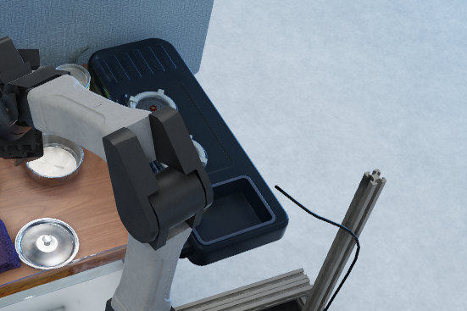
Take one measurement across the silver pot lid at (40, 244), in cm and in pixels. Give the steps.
Physical size ~ 9.7 cm
Edges: (17, 252), (75, 233)
Size in the image = sqrt((75 - 17)**2 + (252 - 233)**2) = 61 px
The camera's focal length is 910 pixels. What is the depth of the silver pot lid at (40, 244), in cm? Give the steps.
Depth = focal length * physical size / size in the image = 910 * 9.7 / 61 = 144.7 cm
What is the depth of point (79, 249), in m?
1.419
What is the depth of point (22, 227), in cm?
142.7
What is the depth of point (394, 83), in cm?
279.8
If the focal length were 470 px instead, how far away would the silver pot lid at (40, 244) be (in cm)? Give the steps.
Depth = focal length * physical size / size in the image = 470 * 9.7 / 61 = 74.7 cm
